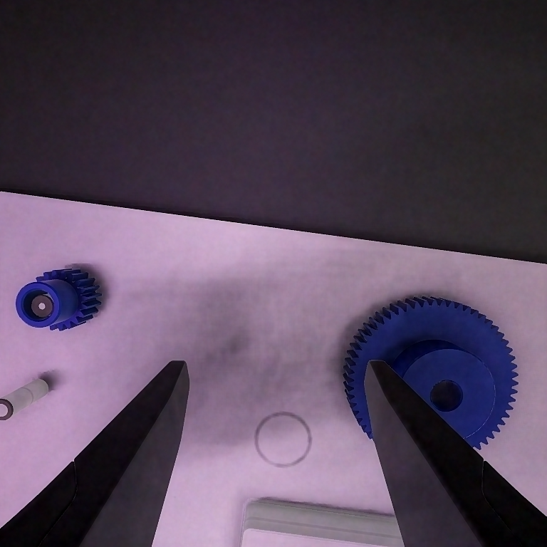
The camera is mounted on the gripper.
Input: How far off is the small blue gear at column 75, row 310 from whoever took this picture (mm)? Digits only.
Output: 123
Input: How far off is the surface at column 206, row 341 from whoever took this picture (mm)? Digits only.
Output: 134
Input: How far off is the surface at column 341, row 389 from whoever took this picture (mm)? Digits only.
Output: 135
Input: How far off is the surface at column 40, row 188 from whoever took this picture (mm)? Digits only.
Output: 138
